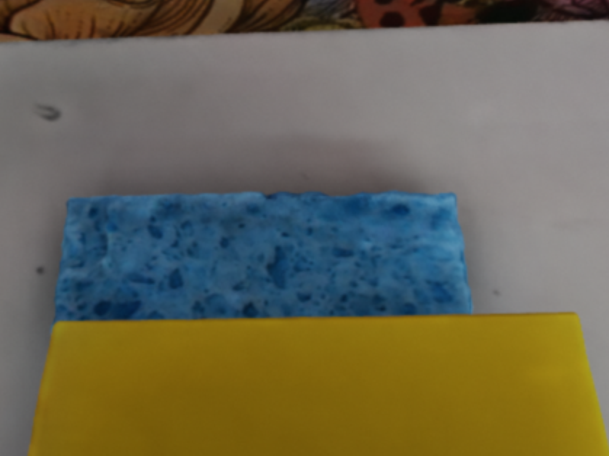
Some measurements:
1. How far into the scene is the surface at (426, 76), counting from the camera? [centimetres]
19.4
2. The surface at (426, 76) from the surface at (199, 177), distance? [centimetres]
6.0
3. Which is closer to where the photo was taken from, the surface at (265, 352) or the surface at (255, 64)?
surface at (265, 352)
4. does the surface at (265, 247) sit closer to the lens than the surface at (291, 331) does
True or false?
False.
